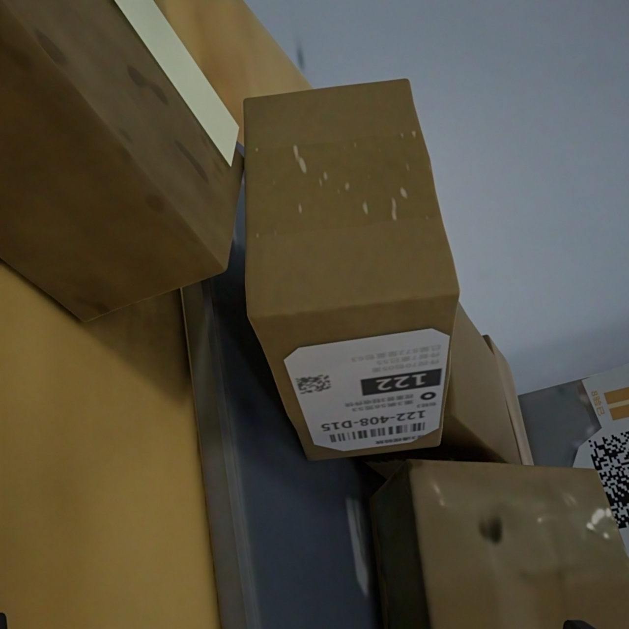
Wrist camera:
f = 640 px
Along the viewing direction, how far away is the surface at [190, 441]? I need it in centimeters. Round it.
31 cm

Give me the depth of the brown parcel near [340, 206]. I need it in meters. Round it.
0.25 m

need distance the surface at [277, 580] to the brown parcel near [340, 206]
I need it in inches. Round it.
7 in

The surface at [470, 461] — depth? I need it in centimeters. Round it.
45 cm

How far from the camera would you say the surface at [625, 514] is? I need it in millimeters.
576 mm

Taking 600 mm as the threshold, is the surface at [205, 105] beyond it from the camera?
no

